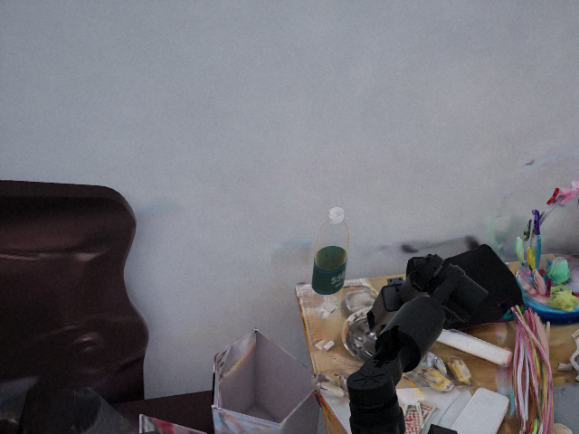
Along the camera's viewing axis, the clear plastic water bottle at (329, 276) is 3.45 m out.
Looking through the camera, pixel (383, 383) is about 2.80 m away.
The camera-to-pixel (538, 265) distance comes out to 3.53 m.
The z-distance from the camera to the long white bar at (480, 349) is 3.44 m.
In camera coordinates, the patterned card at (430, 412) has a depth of 3.34 m.
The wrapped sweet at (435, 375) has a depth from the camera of 3.39 m.
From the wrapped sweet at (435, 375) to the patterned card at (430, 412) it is 0.08 m.
